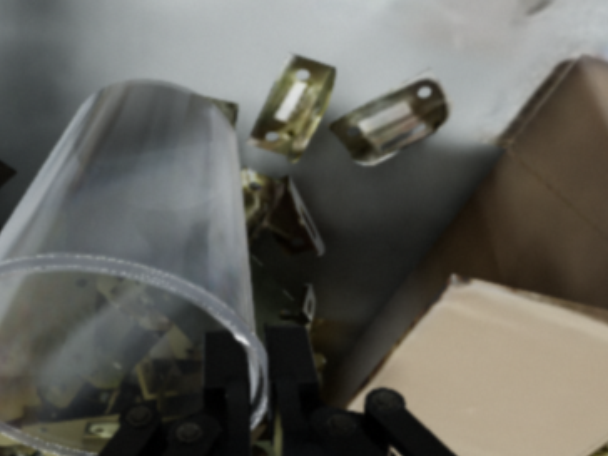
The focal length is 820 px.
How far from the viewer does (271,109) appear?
0.280m

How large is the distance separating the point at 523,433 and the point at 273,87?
134mm

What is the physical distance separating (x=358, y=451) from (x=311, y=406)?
0.016 meters

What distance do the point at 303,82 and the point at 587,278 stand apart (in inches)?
4.23

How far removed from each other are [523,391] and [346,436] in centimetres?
7.3

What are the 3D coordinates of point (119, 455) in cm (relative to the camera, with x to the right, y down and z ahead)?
(-3.1, 3.8, 13.8)

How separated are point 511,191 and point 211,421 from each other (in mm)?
172

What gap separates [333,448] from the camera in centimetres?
14.0

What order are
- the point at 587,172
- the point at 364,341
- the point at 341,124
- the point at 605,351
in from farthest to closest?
the point at 364,341 > the point at 341,124 > the point at 587,172 > the point at 605,351

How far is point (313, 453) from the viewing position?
0.146 metres

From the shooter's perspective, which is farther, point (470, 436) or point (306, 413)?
point (470, 436)

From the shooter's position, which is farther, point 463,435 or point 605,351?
point 463,435

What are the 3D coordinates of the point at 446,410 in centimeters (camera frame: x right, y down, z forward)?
(3.5, 4.5, 20.6)

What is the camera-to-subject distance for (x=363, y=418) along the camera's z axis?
0.493 feet

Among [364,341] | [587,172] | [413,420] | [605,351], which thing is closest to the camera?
[413,420]

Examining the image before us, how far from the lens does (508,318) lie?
181 mm

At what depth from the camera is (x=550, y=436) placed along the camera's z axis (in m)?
0.213

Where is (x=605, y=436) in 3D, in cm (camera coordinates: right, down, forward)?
(7.5, 5.2, 21.1)

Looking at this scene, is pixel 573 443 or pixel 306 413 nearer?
pixel 306 413

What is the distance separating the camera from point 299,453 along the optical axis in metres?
0.146

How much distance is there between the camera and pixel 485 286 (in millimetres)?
176

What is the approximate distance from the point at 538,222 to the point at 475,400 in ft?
0.271

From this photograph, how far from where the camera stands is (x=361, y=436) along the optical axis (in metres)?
0.142
